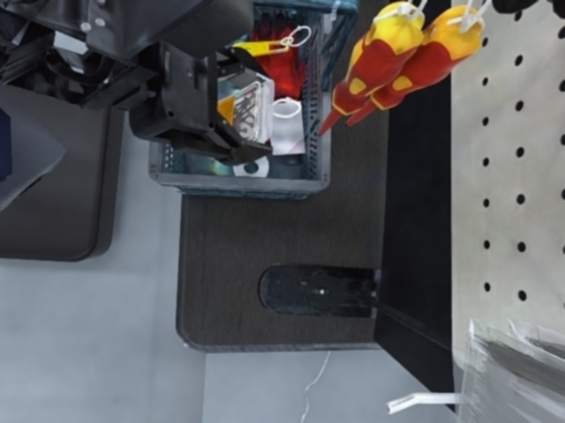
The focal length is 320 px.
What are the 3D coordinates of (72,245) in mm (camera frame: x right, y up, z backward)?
(-623, -101, -961)

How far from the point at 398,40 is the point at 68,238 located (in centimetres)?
107.1

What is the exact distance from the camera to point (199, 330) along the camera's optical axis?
0.493 meters

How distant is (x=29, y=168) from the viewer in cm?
16.1

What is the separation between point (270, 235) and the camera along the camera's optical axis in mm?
513

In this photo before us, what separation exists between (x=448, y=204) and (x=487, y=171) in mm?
140

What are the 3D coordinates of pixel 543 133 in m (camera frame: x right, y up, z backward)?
(0.148, 0.044, -0.183)

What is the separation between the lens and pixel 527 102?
0.637 ft

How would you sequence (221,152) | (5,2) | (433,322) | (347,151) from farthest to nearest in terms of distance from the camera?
(347,151) > (433,322) > (221,152) > (5,2)

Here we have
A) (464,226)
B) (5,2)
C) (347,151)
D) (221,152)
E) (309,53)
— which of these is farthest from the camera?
(347,151)

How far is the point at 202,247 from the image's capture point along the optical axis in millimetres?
501

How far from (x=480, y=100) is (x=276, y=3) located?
7.07 inches

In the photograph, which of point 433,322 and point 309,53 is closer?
point 433,322

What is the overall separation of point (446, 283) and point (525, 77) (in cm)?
22.3

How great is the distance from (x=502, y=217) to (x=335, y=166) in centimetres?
33.4

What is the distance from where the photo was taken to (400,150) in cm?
48.6

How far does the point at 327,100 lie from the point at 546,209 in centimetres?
25.4

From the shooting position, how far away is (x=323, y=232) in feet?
1.712

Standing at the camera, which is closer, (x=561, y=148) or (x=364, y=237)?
(x=561, y=148)

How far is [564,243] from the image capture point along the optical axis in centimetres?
16.9

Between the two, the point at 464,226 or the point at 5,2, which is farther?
the point at 464,226

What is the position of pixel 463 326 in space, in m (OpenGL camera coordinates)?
(0.138, -0.088, -0.246)

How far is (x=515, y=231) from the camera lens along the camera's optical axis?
20.0cm
